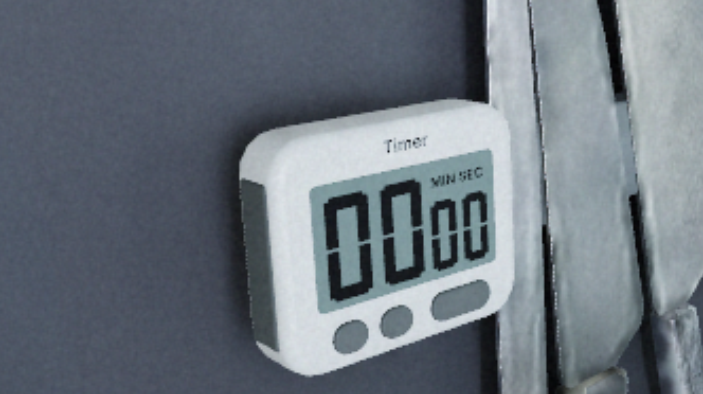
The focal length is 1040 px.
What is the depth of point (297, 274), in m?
0.264
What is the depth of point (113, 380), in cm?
27.5
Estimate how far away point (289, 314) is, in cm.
26.5
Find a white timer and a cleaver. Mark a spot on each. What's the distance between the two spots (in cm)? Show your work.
White timer: at (433, 181), depth ≈ 28.9 cm
Cleaver: at (691, 231), depth ≈ 41.8 cm
Difference across the image ≈ 9.9 cm
Depth difference = 41.8 − 28.9 = 12.9 cm
Total distance = √(difference across the image² + depth difference²) = √(9.9² + 12.9²) = 16.3 cm
